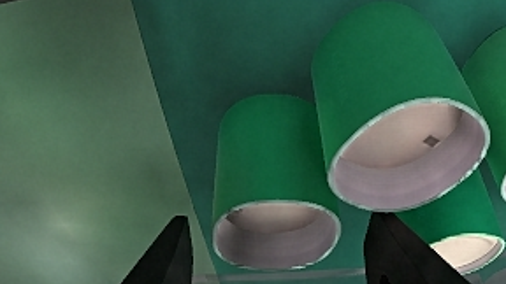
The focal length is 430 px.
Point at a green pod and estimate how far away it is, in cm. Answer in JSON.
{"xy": [376, 63], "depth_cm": 7.1}
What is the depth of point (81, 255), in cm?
174.4
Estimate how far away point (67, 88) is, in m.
1.066
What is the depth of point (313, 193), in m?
0.084
